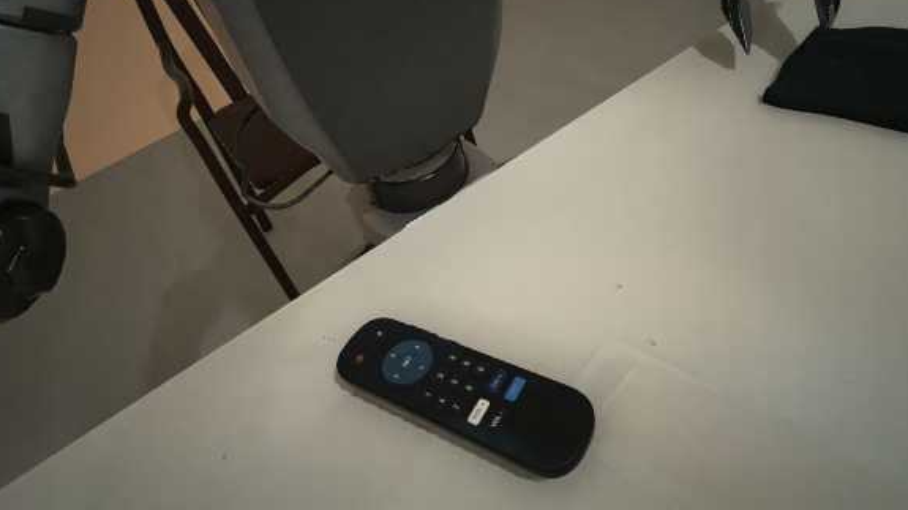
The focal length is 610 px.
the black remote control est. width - 4.3 cm.
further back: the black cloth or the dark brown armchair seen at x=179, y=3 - The dark brown armchair.
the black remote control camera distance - 27.8 cm.
